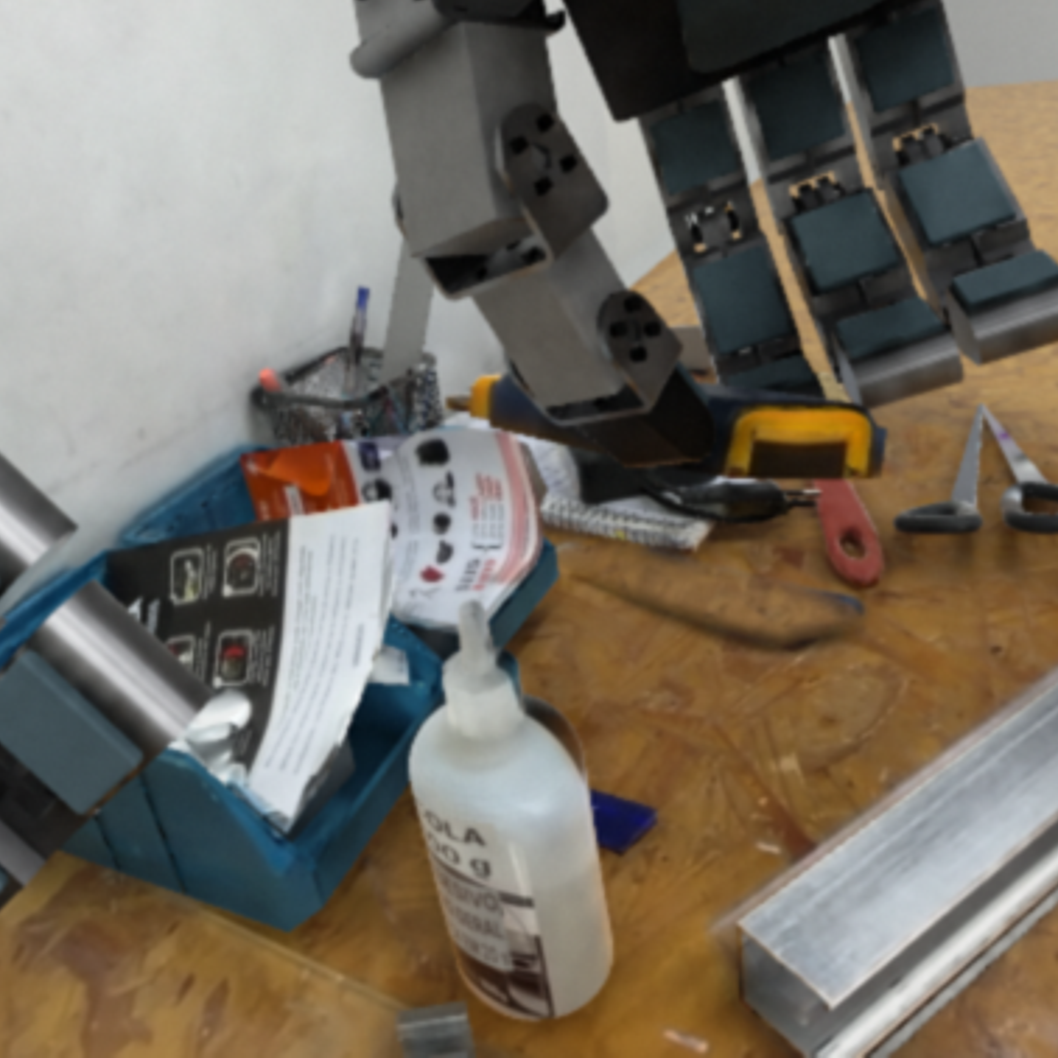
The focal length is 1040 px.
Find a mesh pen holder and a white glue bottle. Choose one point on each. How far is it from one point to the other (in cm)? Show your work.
Mesh pen holder: at (289, 435), depth ≈ 55.5 cm
White glue bottle: at (535, 852), depth ≈ 27.8 cm
Difference across the image ≈ 16.4 cm
Depth difference = 55.5 - 27.8 = 27.7 cm
Total distance = √(difference across the image² + depth difference²) = √(16.4² + 27.7²) = 32.2 cm
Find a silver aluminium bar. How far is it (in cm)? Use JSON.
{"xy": [1020, 801], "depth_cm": 31.1}
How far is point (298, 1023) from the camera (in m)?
0.323
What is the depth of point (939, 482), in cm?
54.5
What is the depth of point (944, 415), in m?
0.611
